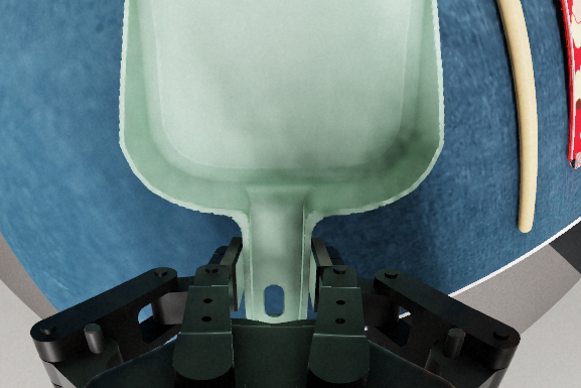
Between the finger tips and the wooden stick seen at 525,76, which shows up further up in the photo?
the wooden stick seen at 525,76
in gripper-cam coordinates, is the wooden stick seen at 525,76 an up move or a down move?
up
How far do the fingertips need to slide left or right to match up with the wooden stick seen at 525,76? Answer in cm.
16.4cm right
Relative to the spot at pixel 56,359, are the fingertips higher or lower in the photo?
higher
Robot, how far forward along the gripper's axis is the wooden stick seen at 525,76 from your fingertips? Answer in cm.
around 1.7cm
